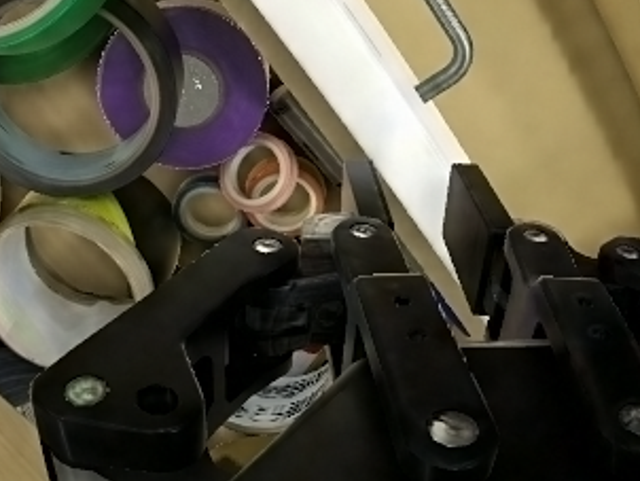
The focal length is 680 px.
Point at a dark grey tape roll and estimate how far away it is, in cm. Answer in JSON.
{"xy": [143, 149], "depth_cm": 26.5}
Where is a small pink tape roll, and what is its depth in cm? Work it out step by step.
Pixel: (232, 191)
Edges: (231, 202), (292, 149)
Span in the image = √((292 − 231)² + (202 − 149)²) = 81 px
True span ≈ 3.6 cm
Depth = focal length × true span ÷ span in the image = 680 × 3.6 ÷ 81 = 30.2 cm
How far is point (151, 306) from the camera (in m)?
0.10
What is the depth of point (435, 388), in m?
0.08
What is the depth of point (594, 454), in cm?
7.4
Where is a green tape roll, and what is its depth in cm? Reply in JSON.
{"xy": [62, 18], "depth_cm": 21.1}
